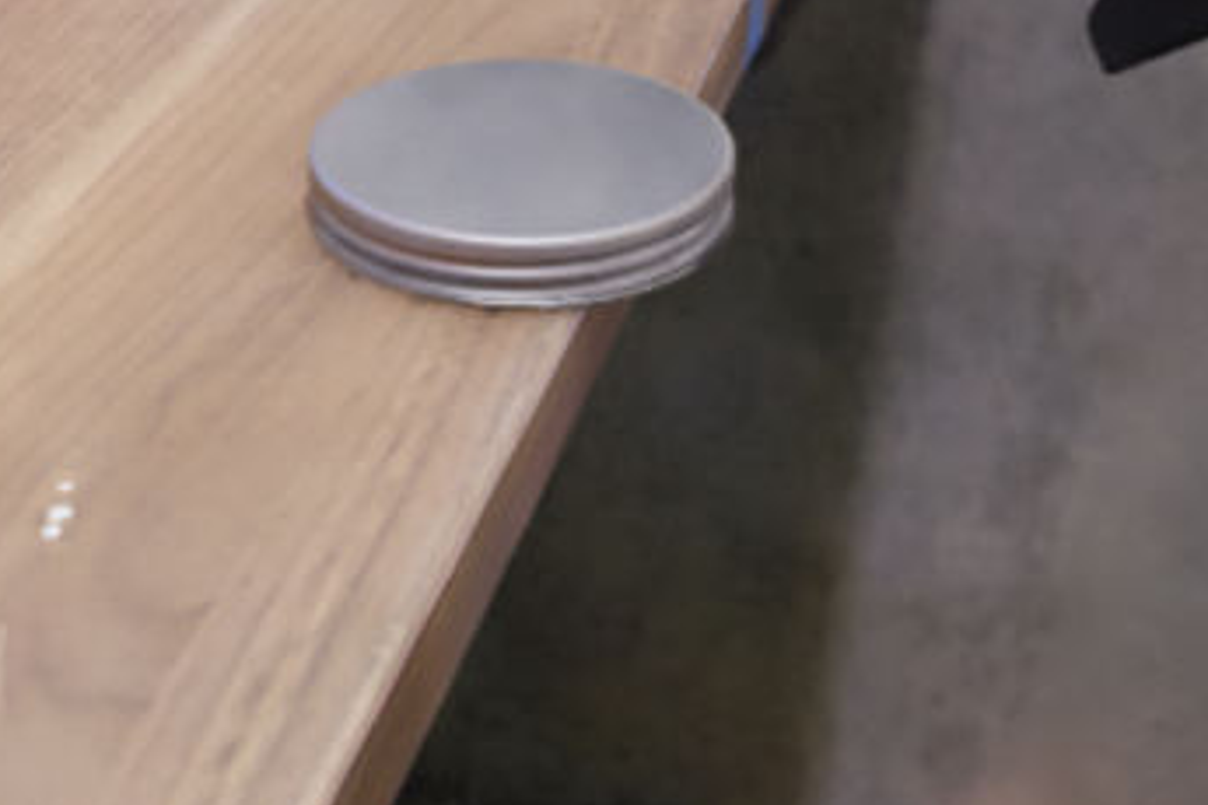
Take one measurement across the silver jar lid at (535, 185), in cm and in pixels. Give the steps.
True size ≈ 8.1 cm
Edge pixels: (308, 185), (731, 185)
Size in the image = 731 − 308 = 423 px
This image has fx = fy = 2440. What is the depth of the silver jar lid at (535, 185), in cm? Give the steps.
Depth = focal length × true size ÷ size in the image = 2440 × 8.1 ÷ 423 = 46.7 cm
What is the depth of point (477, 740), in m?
1.592
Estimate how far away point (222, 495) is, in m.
0.404
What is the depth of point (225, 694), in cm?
35.9
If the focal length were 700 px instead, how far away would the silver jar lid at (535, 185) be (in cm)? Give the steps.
Depth = focal length × true size ÷ size in the image = 700 × 8.1 ÷ 423 = 13.4 cm
